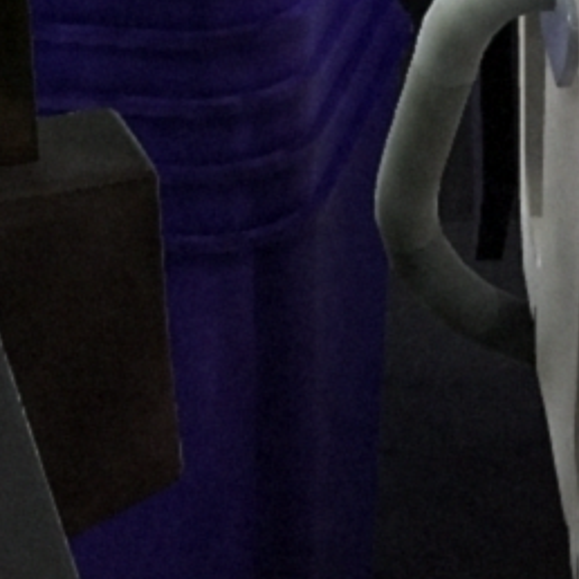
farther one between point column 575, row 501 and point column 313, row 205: Point column 313, row 205
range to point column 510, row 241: 2.05 m
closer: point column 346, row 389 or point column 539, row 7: Point column 539, row 7
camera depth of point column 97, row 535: 1.49 m
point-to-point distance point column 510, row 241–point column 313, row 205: 0.64 m
